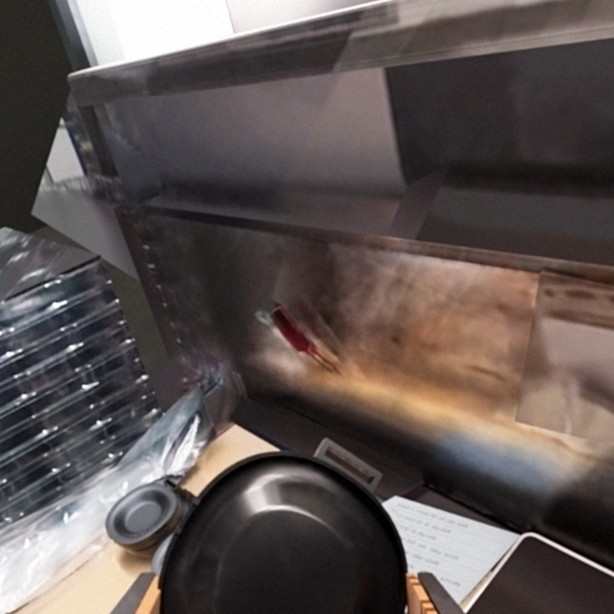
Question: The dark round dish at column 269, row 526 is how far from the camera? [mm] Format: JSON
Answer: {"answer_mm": 154}

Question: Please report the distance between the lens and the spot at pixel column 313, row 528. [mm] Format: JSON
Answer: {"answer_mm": 156}

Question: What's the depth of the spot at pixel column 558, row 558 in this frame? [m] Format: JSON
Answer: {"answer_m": 0.431}

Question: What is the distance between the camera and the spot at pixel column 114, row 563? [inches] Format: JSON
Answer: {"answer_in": 20.8}

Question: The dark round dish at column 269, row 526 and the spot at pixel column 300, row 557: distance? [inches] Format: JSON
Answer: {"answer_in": 0.4}

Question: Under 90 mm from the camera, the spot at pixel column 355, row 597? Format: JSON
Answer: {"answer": false}

